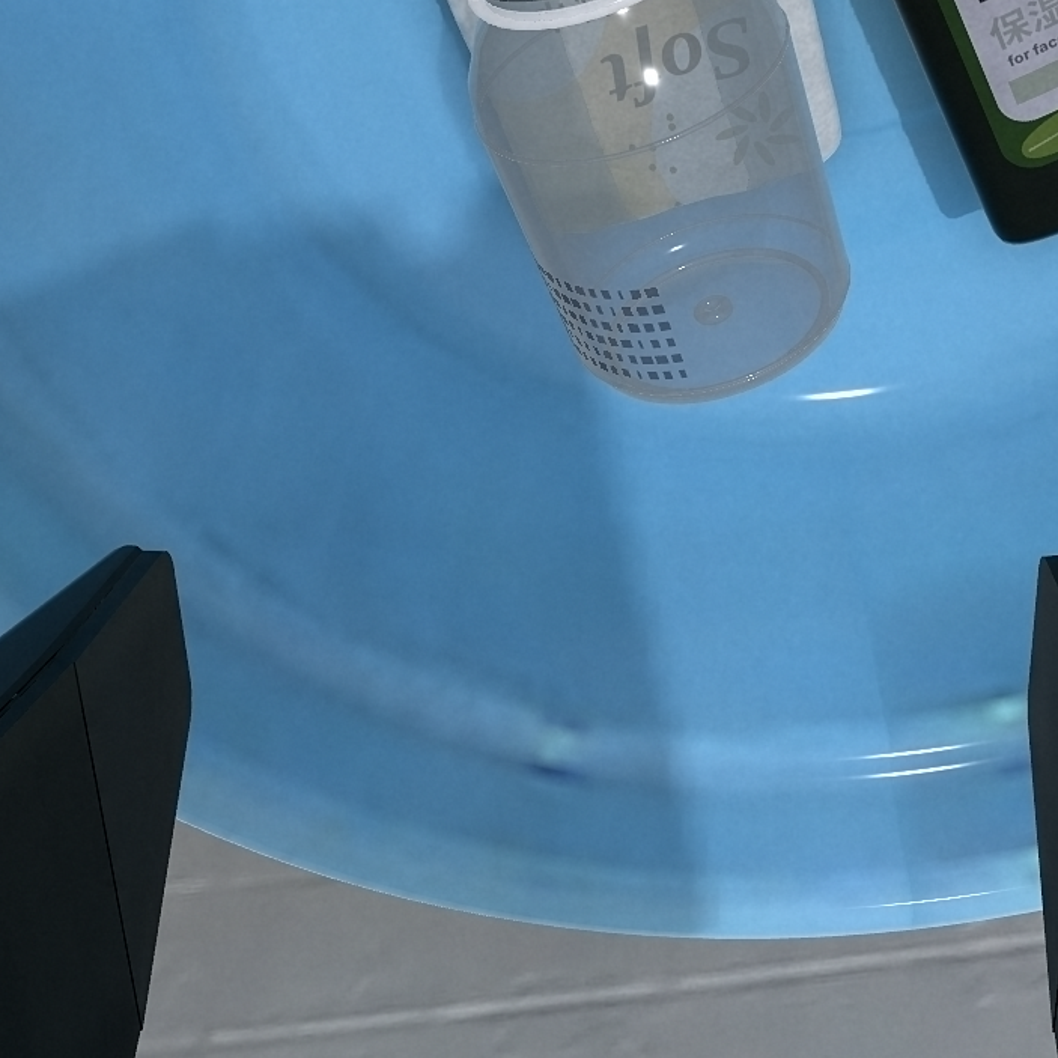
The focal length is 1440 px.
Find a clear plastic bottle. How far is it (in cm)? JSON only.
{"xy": [626, 116], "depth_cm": 16.9}
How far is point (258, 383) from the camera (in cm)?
20.5
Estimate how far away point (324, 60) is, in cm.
21.4
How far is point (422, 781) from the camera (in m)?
0.211
